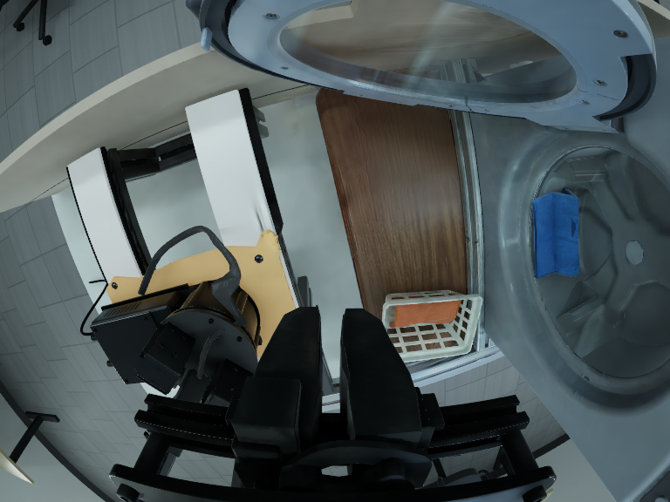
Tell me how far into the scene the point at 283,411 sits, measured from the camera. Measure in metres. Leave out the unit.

0.053

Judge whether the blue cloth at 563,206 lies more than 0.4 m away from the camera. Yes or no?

no

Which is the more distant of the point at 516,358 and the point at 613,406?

point at 516,358

